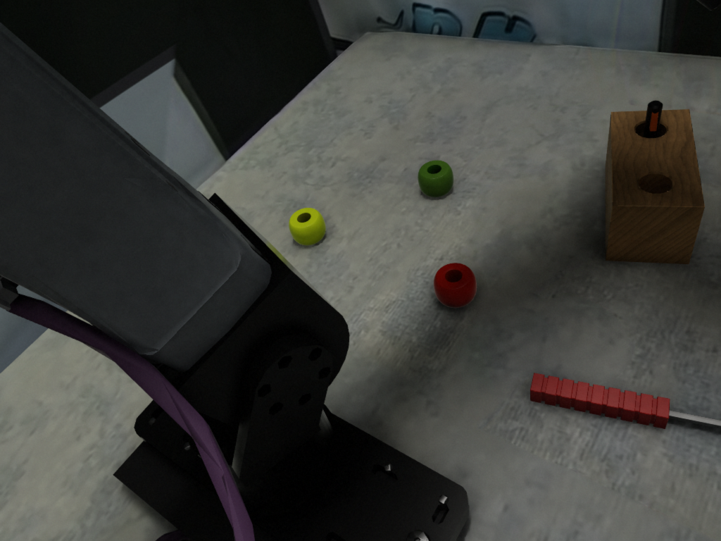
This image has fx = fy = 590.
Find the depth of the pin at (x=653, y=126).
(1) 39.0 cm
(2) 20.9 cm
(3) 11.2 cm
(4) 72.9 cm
1

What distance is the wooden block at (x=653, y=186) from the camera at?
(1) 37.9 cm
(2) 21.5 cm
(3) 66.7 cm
1

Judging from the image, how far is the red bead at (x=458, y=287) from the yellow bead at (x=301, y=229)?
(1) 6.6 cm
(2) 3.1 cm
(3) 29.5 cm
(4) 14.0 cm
4

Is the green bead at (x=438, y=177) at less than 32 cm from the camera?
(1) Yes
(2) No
2

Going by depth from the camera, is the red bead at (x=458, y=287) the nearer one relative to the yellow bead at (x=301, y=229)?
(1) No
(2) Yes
2

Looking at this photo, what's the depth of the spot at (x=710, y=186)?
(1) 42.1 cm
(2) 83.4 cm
1

